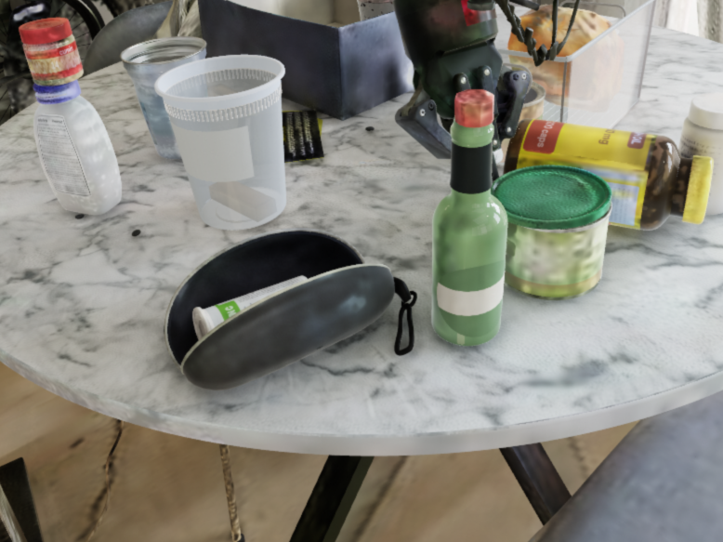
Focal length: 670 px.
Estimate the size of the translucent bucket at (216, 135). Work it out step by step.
Actual size ≈ 16.6 cm
Opposite edges: (219, 56), (220, 229)
Apparent size = √((220 − 219)² + (229 − 56)²) = 173 px
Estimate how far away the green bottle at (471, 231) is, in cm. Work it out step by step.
Actual size ≈ 4.8 cm
Opposite edges: (432, 231), (507, 231)
Apparent size = 507 − 432 = 75 px
Depth = focal length × actual size ÷ apparent size = 670 × 4.8 ÷ 75 = 42.9 cm
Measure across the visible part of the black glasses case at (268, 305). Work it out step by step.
Actual size ≈ 17.0 cm
Opposite edges: (163, 326), (402, 280)
Apparent size = √((402 − 163)² + (326 − 280)²) = 243 px
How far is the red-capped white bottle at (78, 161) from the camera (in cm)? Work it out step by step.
Actual size ≈ 11.6 cm
Opposite edges: (59, 103), (96, 214)
Apparent size = √((96 − 59)² + (214 − 103)²) = 117 px
Depth = focal length × actual size ÷ apparent size = 670 × 11.6 ÷ 117 = 66.4 cm
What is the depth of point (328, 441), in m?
0.41
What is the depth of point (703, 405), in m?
0.76
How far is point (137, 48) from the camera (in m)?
0.77
